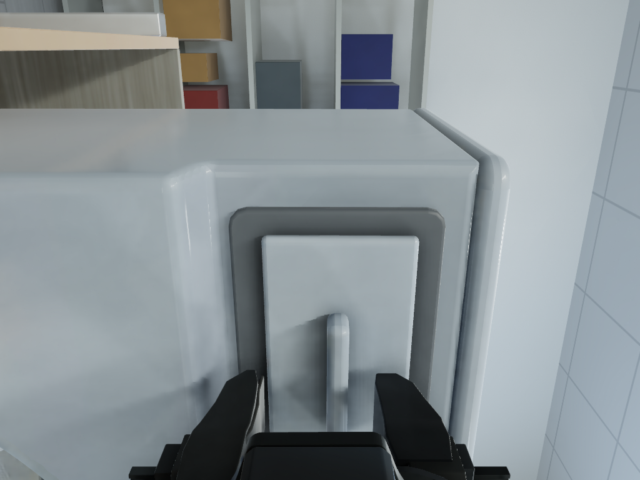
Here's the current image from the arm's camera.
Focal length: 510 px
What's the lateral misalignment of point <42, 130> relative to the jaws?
left by 11.6 cm
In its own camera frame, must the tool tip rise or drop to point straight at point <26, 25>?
up
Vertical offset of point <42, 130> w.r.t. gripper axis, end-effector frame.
up by 7.7 cm
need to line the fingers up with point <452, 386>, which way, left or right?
right
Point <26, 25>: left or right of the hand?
left
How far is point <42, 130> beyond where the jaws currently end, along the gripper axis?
7.2 cm
